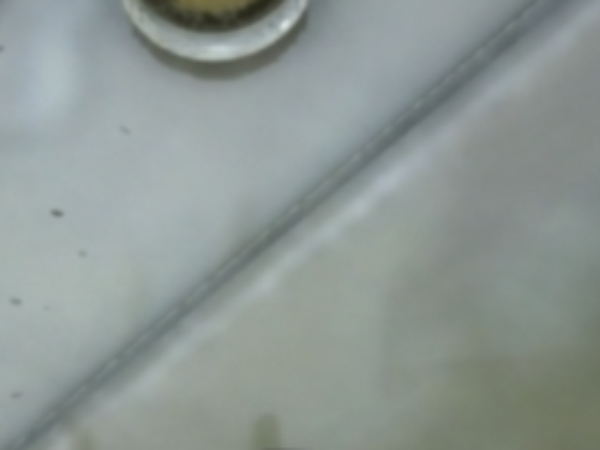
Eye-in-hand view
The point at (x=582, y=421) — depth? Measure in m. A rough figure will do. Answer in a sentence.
In this image, the depth of the point at (x=582, y=421) is roughly 0.34 meters.
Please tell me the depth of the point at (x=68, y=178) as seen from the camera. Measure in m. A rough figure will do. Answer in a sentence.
The estimated depth of the point at (x=68, y=178) from the camera is 0.29 meters.
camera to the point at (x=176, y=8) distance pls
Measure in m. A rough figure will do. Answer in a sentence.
The camera sees the point at (x=176, y=8) at a depth of 0.26 meters.
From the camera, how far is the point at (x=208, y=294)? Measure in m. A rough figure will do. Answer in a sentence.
Along the camera's viewing axis, the point at (x=208, y=294) is 0.33 meters out.
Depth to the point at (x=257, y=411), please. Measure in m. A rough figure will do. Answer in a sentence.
The point at (x=257, y=411) lies at roughly 0.33 meters from the camera.
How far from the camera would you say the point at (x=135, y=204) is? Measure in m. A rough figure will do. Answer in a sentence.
Judging by eye, the point at (x=135, y=204) is 0.30 meters from the camera.
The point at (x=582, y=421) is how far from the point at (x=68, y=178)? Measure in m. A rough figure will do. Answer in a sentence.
As the crow flies, the point at (x=68, y=178) to the point at (x=582, y=421) is 0.17 meters.
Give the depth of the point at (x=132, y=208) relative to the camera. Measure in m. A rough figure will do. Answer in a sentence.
The picture puts the point at (x=132, y=208) at a depth of 0.30 meters.
